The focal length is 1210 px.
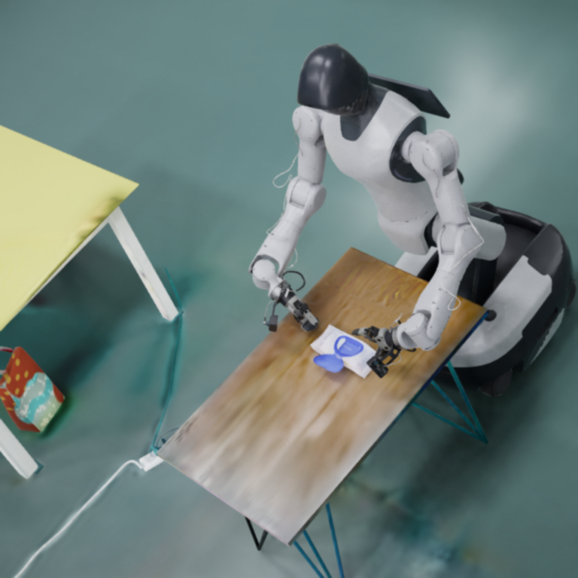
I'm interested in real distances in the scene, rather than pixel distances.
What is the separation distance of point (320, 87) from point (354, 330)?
78.3 cm

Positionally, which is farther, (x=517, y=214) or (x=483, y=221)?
(x=517, y=214)

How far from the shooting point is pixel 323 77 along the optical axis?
138.26 inches

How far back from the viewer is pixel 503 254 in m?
4.71

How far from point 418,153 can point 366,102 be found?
0.22 meters

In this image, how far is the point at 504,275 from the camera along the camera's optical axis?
4.47m

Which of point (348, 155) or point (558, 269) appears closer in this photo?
point (348, 155)

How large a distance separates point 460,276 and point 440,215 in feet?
0.65

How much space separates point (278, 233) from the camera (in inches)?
161.30

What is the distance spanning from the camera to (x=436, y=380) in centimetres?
453.6

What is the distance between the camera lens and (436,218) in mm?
4070

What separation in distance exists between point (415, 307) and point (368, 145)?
0.52 m

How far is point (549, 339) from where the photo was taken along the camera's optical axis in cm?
460.4

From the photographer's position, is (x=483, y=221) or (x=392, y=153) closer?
(x=392, y=153)

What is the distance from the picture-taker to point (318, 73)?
3517 mm

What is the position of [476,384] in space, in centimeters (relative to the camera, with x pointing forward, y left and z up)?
(445.8, -68.7, -35.0)

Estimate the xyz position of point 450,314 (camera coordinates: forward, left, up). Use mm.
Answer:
(3669, -488, -76)
